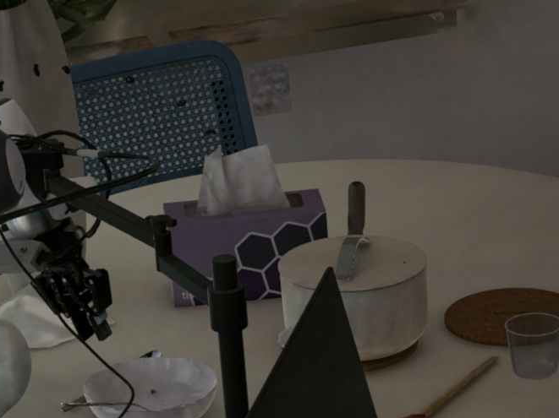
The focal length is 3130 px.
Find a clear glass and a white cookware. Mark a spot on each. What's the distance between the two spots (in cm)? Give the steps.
Clear glass: at (527, 361), depth: about 414.5 cm
White cookware: at (380, 257), depth: about 426.8 cm
Difference across the image: about 23.0 cm
Depth difference = 426.8 - 414.5 = 12.3 cm
Distance = sqrt(difference across the image^2 + depth difference^2) = sqrt(23.0^2 + 12.3^2) = 26.1 cm
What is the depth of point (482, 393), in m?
4.137
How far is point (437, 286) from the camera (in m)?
4.492
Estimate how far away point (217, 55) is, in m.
5.362
